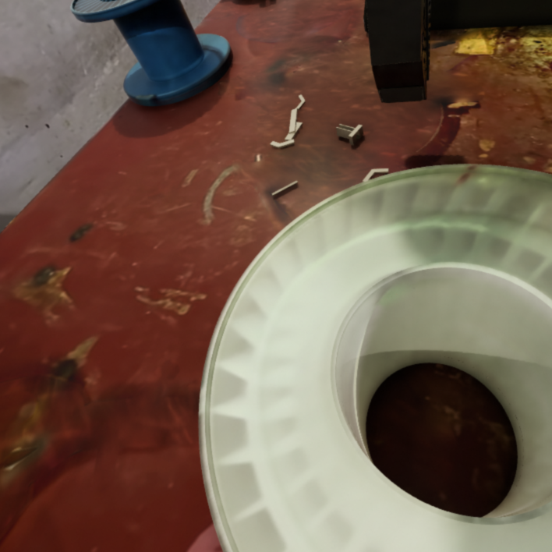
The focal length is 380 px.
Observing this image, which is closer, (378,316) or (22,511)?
(378,316)

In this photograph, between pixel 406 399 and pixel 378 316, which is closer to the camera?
pixel 378 316

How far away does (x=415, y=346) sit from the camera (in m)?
0.167

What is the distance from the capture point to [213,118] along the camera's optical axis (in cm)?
35.9

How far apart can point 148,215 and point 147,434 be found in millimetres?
167

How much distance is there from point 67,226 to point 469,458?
33.4 cm

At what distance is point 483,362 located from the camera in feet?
0.513

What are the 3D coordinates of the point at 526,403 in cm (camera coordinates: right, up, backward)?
(9.3, -4.7, -13.8)

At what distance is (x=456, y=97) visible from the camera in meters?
0.275

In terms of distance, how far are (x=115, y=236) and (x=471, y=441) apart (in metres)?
0.276

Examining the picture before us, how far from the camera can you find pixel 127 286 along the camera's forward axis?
0.275m

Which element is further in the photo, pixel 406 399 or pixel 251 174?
pixel 251 174

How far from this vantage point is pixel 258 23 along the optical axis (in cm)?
44.5

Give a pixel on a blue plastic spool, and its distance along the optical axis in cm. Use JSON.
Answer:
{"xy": [192, 66], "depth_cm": 40.0}

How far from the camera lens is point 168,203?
31.0cm

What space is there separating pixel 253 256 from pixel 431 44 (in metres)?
0.265

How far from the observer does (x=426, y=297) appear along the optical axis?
129 millimetres

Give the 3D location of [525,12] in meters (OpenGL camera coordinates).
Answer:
(0.212, 0.224, -0.282)
